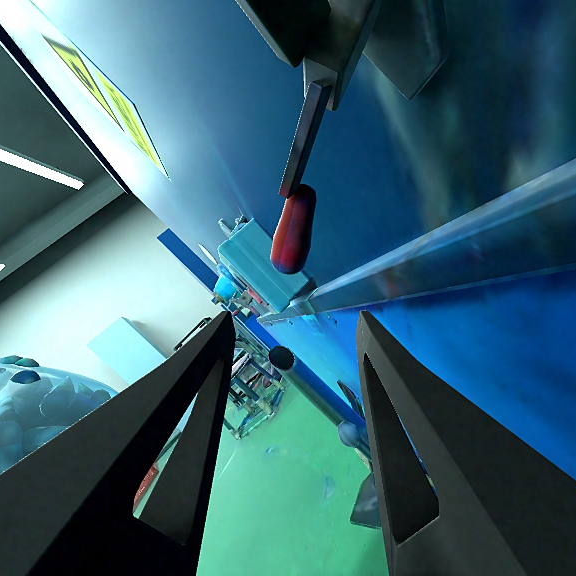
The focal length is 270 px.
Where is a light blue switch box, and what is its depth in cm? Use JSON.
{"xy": [272, 291], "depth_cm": 28.6}
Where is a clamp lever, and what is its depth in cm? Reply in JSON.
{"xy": [293, 254], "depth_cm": 10.7}
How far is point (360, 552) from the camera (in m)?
0.57
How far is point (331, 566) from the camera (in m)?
0.59
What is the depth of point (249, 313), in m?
1.74
